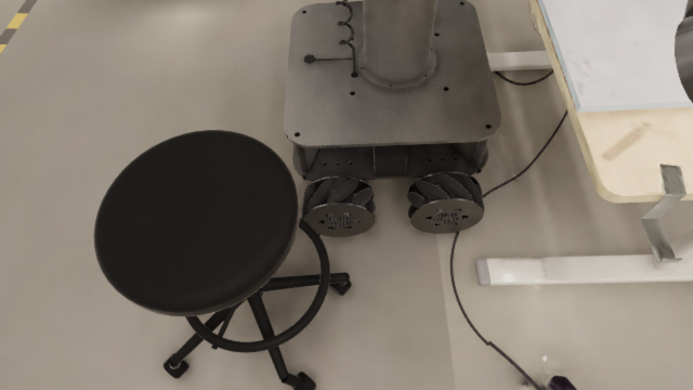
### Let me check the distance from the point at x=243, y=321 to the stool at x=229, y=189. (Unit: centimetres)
51.4 cm

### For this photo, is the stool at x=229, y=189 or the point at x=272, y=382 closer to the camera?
the stool at x=229, y=189

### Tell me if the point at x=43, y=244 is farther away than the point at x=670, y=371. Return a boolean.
true

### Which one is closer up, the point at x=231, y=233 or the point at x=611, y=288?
the point at x=231, y=233

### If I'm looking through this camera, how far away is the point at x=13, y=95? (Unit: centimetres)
154.7 cm

